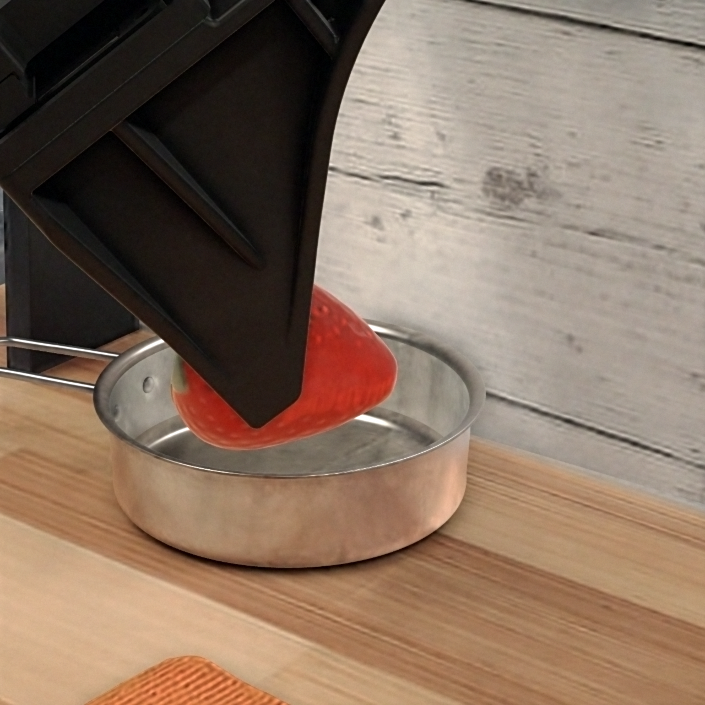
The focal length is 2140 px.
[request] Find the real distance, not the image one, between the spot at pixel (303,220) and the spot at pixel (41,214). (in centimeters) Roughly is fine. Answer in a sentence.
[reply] The spot at pixel (303,220) and the spot at pixel (41,214) sit about 5 cm from each other.
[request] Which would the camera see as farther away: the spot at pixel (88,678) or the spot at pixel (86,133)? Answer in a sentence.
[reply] Of the spot at pixel (88,678) and the spot at pixel (86,133), the more remote from the camera is the spot at pixel (88,678).
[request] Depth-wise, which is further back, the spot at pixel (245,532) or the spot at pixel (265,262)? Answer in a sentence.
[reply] Of the pair the spot at pixel (245,532) and the spot at pixel (265,262), the one farther out is the spot at pixel (245,532).
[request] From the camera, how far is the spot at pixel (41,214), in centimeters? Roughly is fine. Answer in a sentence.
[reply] In camera coordinates, the spot at pixel (41,214) has a depth of 39 cm.
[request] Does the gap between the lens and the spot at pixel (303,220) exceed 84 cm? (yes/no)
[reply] No.
